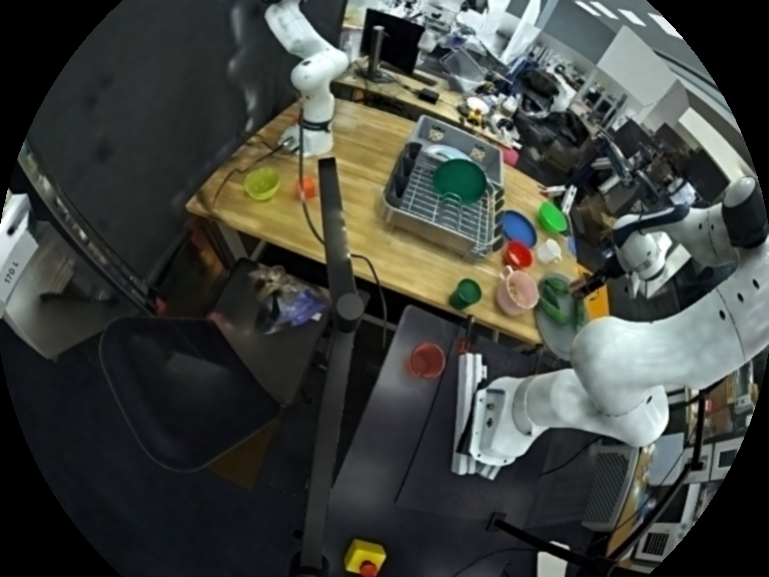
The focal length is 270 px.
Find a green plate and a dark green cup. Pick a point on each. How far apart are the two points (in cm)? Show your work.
Green plate: at (446, 175), depth ≈ 83.3 cm
Dark green cup: at (470, 290), depth ≈ 75.6 cm
Gap across the image ≈ 38.5 cm
Depth gap = 83.3 − 75.6 = 7.7 cm
Straight-line distance = √(gap across the image² + depth gap²) = √(38.5² + 7.7²) = 39.3 cm
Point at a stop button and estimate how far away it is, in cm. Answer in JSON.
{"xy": [358, 561], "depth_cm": 36.7}
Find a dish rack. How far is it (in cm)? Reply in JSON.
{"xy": [473, 232], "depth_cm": 88.1}
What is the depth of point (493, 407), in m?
0.514
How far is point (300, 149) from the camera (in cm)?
24.8
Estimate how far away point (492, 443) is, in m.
0.467
